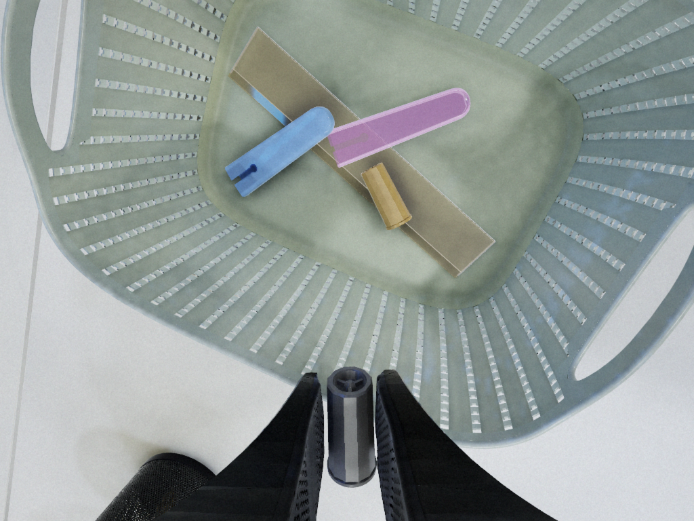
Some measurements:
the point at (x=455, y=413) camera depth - 0.158 metres
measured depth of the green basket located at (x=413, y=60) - 0.191 metres
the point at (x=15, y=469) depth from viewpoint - 0.369 metres
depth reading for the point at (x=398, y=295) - 0.225 metres
